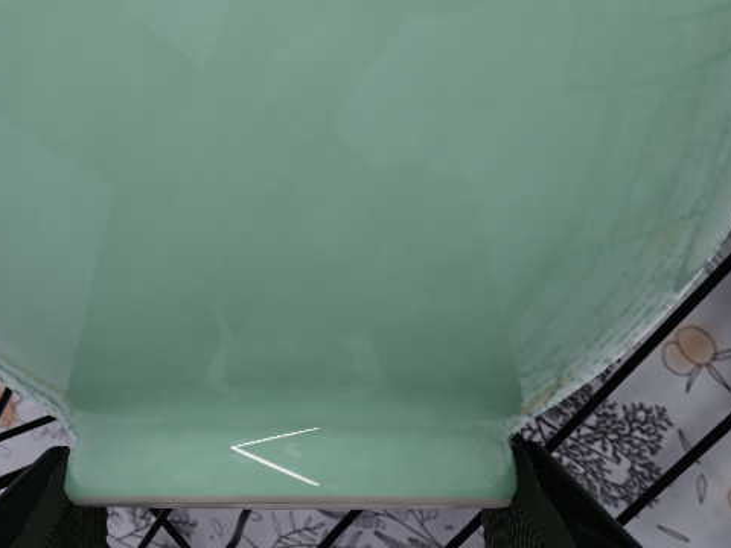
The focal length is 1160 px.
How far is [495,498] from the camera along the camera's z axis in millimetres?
111

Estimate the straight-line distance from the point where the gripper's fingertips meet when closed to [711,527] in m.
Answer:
0.212

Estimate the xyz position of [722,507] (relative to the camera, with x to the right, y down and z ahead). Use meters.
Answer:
(0.095, 0.062, 0.311)

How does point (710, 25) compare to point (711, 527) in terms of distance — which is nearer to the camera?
point (710, 25)

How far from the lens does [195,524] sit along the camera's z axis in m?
0.431

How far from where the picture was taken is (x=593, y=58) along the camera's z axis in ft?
0.289

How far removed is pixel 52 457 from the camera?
0.408ft

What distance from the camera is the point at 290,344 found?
0.095 m

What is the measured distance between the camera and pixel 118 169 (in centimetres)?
8.6

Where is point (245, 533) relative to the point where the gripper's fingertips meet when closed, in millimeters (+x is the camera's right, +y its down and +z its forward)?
(-35, 67, 284)

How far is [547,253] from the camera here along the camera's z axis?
3.74 inches

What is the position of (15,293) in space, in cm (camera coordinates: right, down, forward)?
(-3.0, 0.2, 9.7)

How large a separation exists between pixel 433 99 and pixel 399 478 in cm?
3.6

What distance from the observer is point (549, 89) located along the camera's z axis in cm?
8.7

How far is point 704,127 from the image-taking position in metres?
0.098

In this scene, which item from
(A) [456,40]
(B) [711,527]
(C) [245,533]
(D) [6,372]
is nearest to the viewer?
(A) [456,40]

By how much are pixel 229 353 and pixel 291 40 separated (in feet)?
0.091

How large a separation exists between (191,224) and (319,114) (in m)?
0.013

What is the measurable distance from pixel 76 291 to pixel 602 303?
4.6 centimetres

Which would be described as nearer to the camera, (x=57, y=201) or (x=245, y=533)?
(x=57, y=201)

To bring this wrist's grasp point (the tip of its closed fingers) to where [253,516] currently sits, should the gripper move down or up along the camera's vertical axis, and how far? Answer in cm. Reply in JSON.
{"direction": "down", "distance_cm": 6.0}

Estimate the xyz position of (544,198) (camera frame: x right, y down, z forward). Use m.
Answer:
(0.014, -0.006, 0.092)

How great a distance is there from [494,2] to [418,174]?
0.045 feet

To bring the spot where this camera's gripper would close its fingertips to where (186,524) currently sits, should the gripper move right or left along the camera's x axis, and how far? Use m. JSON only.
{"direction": "left", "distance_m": 0.060}

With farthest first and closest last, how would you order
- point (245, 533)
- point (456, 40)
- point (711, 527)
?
point (245, 533), point (711, 527), point (456, 40)

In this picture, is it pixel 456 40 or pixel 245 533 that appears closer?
pixel 456 40
